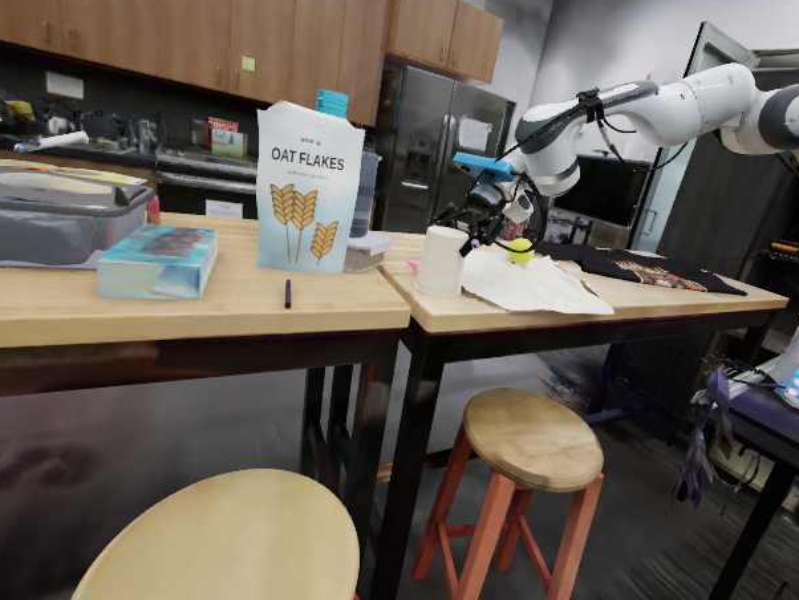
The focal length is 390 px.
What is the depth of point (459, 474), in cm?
103.7
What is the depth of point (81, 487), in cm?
123.3
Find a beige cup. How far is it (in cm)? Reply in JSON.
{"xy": [439, 278], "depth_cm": 73.9}
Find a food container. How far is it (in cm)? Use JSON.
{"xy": [353, 262], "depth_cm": 77.7}
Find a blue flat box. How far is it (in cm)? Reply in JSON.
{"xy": [126, 272], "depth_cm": 50.1}
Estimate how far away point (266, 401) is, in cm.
178.5
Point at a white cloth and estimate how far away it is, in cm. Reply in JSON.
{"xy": [519, 294], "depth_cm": 84.2}
